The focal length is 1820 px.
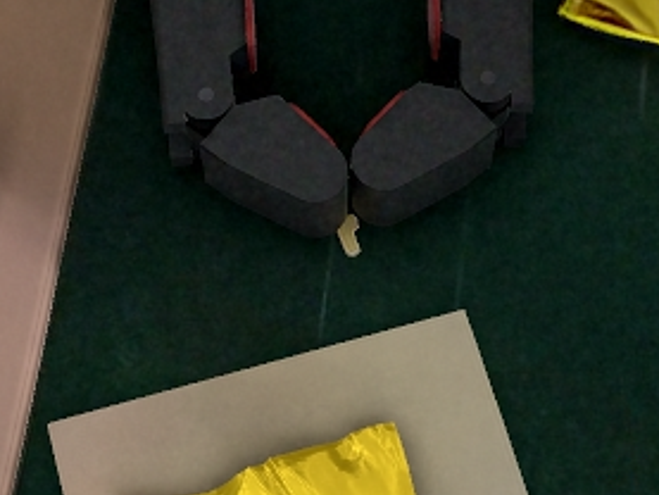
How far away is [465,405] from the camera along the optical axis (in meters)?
0.689

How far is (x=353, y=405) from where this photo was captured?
0.690 m

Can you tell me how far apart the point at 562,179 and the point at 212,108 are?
14.5 cm

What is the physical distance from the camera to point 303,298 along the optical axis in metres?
0.711

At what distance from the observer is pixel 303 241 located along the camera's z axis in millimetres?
722

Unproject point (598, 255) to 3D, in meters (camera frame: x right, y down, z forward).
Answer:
(0.106, 0.003, 0.717)

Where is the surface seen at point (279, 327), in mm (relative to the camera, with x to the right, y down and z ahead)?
(-19, 31, 706)

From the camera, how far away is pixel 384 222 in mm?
718

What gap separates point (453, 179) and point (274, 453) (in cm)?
12.8

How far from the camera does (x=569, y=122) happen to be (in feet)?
2.438

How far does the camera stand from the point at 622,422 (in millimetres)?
687

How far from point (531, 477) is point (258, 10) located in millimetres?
231

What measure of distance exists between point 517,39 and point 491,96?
2.7 centimetres

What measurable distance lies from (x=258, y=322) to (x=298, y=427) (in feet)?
0.153

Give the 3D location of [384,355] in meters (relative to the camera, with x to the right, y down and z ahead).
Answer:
(0.021, 0.042, 0.699)

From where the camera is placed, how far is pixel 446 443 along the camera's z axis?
2.241 feet

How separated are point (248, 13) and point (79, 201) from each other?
102 millimetres

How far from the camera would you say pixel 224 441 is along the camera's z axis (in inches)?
26.96
